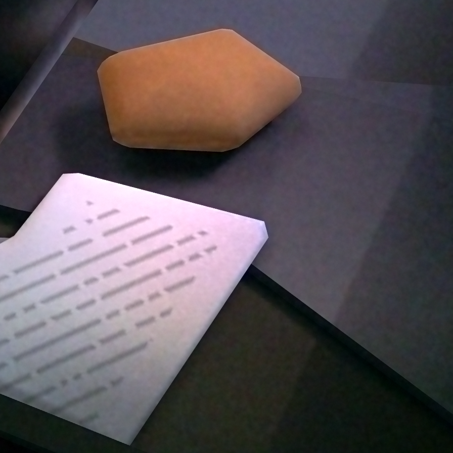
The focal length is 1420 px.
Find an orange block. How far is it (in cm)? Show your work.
Location: (204, 72)
Endpoints: (107, 116), (294, 73)
Size in the image = √((294 − 107)² + (116 − 73)²) = 192 px
True size ≈ 6.2 cm
Distance from the camera = focal length × true size / size in the image = 1420 × 6.2 / 192 = 45.9 cm
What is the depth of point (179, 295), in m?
0.41
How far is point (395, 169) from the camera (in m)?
0.46
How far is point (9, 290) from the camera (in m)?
0.41
